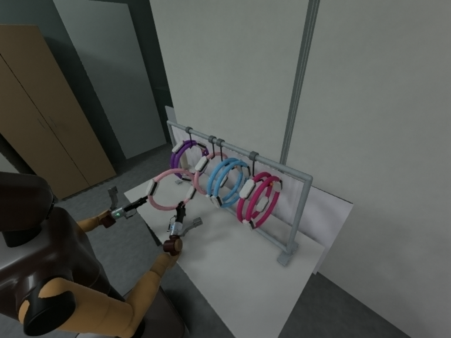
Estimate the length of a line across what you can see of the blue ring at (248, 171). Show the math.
Actual size ~ 27.4 cm
Opposite edges: (218, 208), (242, 161)
Size in the image = sqrt((242 - 218)**2 + (208 - 161)**2) = 53 px
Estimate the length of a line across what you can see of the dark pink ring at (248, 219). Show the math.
Actual size ~ 27.5 cm
Opposite edges: (248, 230), (276, 176)
Size in the image = sqrt((276 - 248)**2 + (230 - 176)**2) = 61 px
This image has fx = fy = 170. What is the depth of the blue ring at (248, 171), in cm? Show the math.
Depth = focal length * actual size / size in the image = 170 * 27.4 / 53 = 87.9 cm
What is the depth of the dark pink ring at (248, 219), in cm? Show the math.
Depth = focal length * actual size / size in the image = 170 * 27.5 / 61 = 76.6 cm
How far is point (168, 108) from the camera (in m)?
2.079
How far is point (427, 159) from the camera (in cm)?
68.6
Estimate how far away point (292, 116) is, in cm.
100.0
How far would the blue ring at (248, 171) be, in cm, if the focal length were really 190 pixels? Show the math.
Depth = focal length * actual size / size in the image = 190 * 27.4 / 53 = 98.2 cm
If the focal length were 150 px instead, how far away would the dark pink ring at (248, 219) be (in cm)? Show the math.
Depth = focal length * actual size / size in the image = 150 * 27.5 / 61 = 67.6 cm
